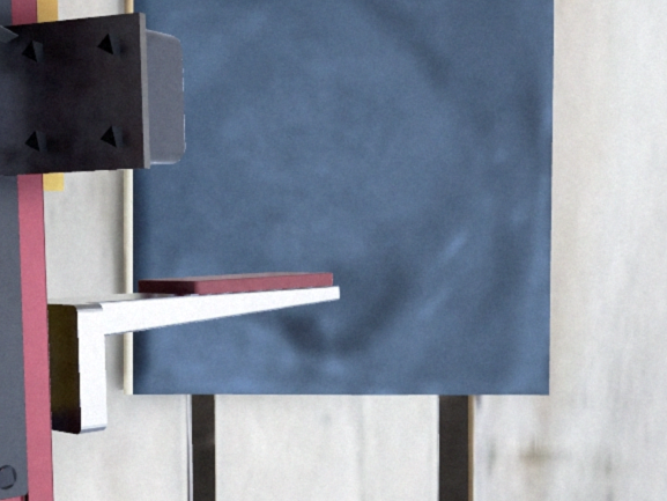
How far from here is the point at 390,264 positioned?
0.37 metres

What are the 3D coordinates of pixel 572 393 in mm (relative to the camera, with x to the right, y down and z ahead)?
(67, 40, 370)

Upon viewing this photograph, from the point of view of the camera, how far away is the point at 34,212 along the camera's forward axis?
254mm

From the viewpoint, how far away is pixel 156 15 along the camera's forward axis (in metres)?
0.36

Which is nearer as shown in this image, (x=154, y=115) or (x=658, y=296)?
(x=154, y=115)

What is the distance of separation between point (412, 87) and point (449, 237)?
43 mm

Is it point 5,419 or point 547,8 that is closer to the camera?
point 5,419

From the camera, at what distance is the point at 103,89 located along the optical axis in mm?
234

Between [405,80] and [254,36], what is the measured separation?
0.04 meters

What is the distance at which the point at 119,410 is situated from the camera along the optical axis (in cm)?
36.7

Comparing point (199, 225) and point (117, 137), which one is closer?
point (117, 137)

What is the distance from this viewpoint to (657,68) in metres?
0.37

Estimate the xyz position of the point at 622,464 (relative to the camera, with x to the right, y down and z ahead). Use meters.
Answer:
(0.081, 0.060, 0.371)

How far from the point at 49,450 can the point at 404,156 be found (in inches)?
5.84

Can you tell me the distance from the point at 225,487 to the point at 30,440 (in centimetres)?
12.2

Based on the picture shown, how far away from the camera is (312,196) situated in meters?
0.37

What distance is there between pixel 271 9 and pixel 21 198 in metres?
0.13

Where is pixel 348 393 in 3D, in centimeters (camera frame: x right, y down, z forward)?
(0.4, 4.0, 36.7)

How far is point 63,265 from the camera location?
0.37 m

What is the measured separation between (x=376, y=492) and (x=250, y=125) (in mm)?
107

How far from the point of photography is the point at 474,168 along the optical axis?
368 mm
